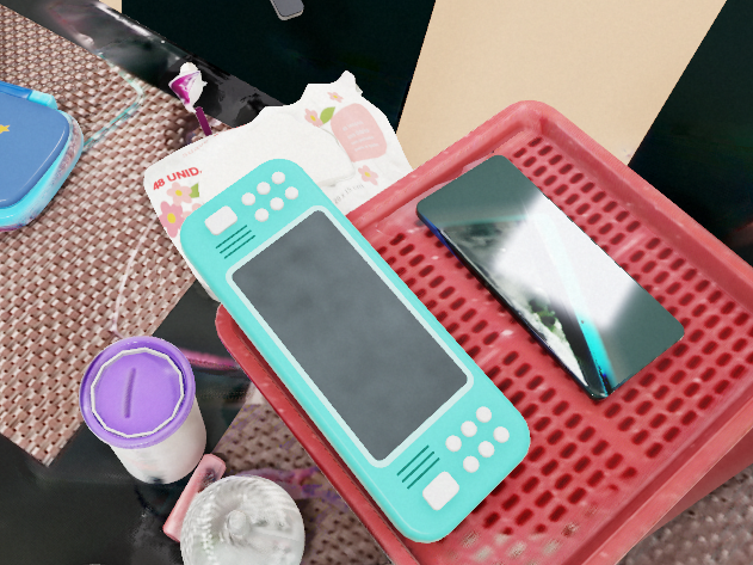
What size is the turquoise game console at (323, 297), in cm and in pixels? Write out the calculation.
True span ~ 22.0 cm
Endpoints: (234, 182), (481, 501)
Span in pixels = sqrt((481 - 234)**2 + (501 - 182)**2) = 403 px
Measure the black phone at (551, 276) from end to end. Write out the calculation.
True span ~ 15.9 cm
Endpoints: (453, 179), (643, 368)
Span in pixels = sqrt((643 - 453)**2 + (368 - 179)**2) = 268 px
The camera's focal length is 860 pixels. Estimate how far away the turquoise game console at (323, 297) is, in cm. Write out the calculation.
Depth = focal length * true span / span in pixels = 860 * 22.0 / 403 = 46.9 cm
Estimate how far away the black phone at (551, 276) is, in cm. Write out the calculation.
Depth = focal length * true span / span in pixels = 860 * 15.9 / 268 = 51.0 cm
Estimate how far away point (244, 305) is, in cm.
47.2
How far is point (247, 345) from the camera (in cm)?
49.8
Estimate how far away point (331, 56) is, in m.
0.988
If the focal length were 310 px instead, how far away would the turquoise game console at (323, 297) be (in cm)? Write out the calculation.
Depth = focal length * true span / span in pixels = 310 * 22.0 / 403 = 16.9 cm
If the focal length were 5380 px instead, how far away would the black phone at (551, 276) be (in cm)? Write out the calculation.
Depth = focal length * true span / span in pixels = 5380 * 15.9 / 268 = 319.2 cm
